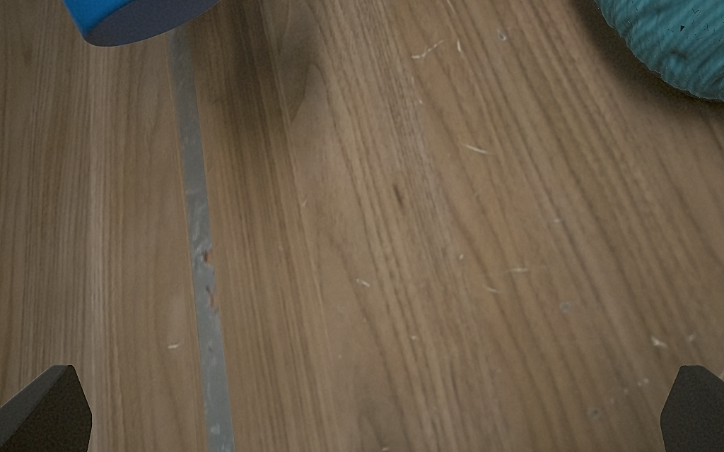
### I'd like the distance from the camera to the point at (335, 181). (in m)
0.398 m

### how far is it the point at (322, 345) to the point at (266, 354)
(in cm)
3.6 cm

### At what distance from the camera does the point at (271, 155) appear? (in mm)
432 mm

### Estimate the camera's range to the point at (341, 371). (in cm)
35.5 cm

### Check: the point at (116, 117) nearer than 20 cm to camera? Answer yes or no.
No

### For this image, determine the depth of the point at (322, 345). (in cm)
36.6 cm

